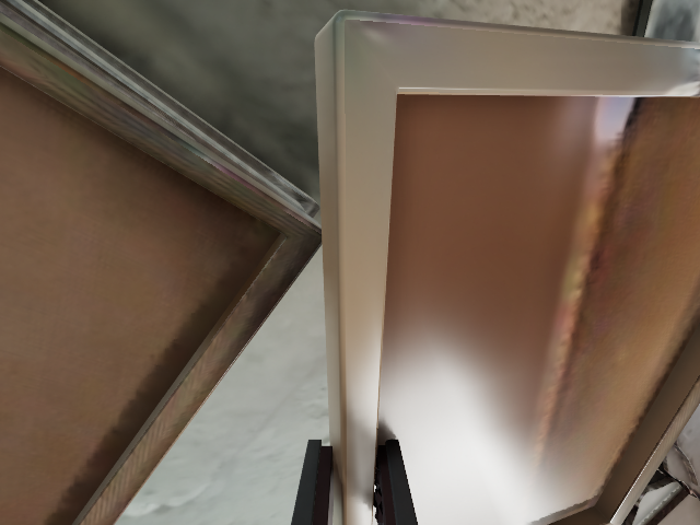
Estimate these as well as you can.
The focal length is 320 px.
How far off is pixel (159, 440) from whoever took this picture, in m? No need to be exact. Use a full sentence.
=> Pixel (159, 440) has a depth from the camera of 0.11 meters.
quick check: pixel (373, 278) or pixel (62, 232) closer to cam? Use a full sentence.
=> Of the two, pixel (373, 278) and pixel (62, 232), the one nearest the camera is pixel (373, 278).
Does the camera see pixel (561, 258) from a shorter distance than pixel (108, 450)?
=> Yes
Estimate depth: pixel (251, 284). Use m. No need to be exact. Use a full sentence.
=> Pixel (251, 284) appears at a camera distance of 0.10 meters.
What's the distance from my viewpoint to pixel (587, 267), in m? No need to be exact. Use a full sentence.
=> The estimated depth of pixel (587, 267) from the camera is 0.08 meters.
